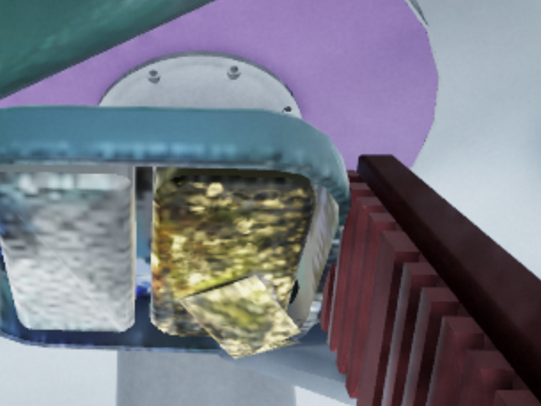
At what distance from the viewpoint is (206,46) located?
0.72 metres

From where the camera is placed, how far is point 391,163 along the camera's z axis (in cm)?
7.9

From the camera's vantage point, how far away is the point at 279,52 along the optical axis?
74.1 centimetres

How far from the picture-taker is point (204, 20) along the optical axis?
0.70 metres

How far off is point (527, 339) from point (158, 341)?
0.06m

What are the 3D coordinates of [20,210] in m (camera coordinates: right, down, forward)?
(-0.027, 0.001, 0.070)

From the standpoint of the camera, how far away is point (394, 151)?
2.884ft

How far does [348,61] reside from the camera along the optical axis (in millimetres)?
762

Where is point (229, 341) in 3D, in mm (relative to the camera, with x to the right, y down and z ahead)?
(-6, 18, 90)

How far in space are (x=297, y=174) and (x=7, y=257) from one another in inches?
1.38

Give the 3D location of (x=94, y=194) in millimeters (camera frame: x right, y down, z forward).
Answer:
(-18, -1, 69)

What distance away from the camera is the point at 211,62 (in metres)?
0.73

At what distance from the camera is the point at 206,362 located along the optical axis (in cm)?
54.2

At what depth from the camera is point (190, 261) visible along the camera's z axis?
8.0 cm
